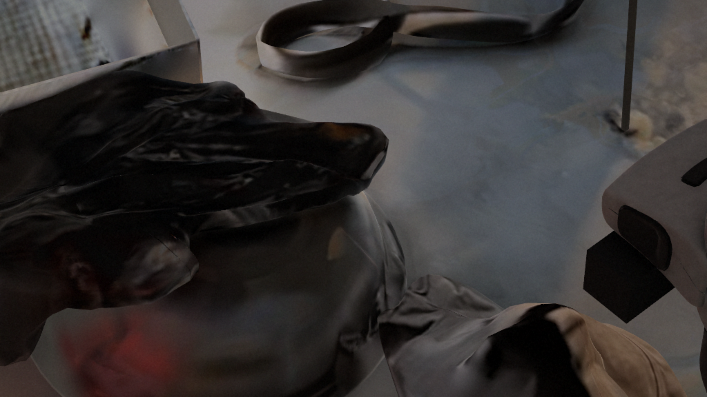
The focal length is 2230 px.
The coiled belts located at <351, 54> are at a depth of 1.36 metres.
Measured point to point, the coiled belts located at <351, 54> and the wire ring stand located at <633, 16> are 0.18 metres apart.
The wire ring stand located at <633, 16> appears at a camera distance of 1.28 metres.
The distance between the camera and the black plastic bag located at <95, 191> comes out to 1.19 metres.
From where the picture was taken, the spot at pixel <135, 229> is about 1.16 metres away.
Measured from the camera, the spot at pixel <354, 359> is 1.21 metres away.
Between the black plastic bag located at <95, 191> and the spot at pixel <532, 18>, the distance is 0.33 metres.
